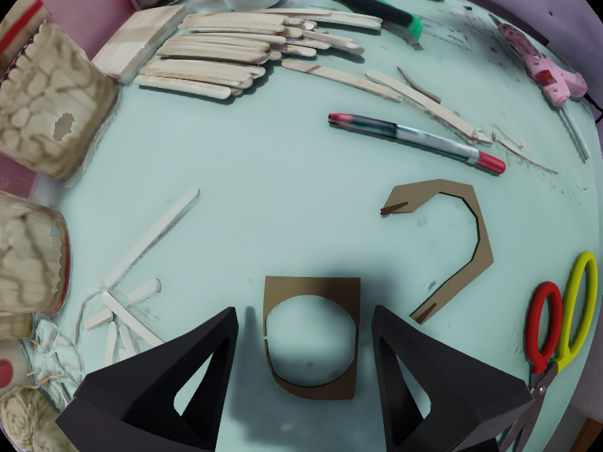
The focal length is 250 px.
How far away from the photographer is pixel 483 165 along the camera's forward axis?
0.13 m

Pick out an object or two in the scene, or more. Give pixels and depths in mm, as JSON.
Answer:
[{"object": "pale beige block", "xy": [138, 42], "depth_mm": 168}, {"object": "serrated rim container", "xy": [67, 133], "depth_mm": 137}, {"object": "scissors", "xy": [560, 321], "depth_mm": 97}, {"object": "brown cardboard cutout", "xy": [341, 388], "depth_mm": 114}, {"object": "curved brown cardboard offcut", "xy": [415, 196], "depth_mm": 130}, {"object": "craft stick", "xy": [191, 51], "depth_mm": 153}]

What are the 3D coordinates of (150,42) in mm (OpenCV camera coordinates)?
(-150, -182, 169)

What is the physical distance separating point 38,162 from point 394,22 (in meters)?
0.32

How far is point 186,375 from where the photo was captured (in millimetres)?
60

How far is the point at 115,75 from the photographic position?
0.531ft

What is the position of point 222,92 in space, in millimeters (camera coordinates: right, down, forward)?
(-53, -91, 147)

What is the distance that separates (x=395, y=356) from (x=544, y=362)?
5.24 inches

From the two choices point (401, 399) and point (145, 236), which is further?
point (145, 236)

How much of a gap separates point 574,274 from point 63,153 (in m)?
0.43

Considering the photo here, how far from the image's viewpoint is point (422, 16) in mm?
160

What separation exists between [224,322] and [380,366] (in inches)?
2.65

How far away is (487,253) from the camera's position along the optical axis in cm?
12.0

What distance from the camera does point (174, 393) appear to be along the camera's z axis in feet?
0.17

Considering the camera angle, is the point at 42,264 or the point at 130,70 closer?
the point at 42,264

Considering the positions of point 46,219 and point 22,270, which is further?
point 46,219

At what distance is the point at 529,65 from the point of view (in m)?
0.13

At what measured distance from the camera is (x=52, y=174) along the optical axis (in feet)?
0.47
